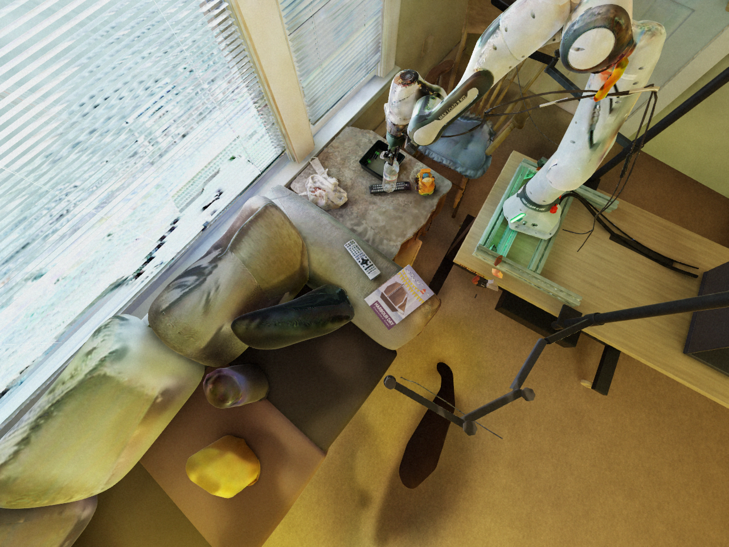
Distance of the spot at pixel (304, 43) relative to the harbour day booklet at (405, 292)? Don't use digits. One thousand forty-one millimetres
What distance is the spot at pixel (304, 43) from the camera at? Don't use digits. One thousand fifty-eight millimetres
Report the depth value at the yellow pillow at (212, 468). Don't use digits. Nine hundred fifty millimetres
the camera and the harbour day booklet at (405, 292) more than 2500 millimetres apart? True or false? False
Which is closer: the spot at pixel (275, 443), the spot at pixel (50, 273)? The spot at pixel (50, 273)
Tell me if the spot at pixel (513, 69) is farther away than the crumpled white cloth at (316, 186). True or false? True
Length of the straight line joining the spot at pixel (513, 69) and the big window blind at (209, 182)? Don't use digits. Two thousand five hundred four millimetres
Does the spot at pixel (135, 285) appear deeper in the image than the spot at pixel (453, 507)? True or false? False
